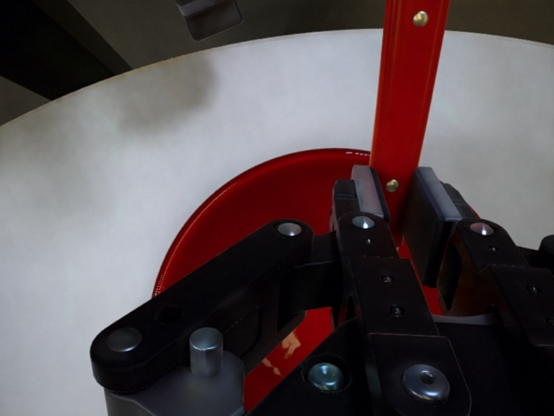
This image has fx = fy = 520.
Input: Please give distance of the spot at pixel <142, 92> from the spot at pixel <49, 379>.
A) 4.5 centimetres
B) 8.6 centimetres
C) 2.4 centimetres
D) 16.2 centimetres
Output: D)
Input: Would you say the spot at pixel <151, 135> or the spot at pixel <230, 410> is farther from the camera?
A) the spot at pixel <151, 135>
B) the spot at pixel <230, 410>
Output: A)
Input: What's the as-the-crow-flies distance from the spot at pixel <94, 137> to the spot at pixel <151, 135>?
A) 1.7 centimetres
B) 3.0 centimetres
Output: B)
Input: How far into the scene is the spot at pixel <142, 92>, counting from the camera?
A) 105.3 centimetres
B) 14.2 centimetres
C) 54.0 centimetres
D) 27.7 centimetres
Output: D)
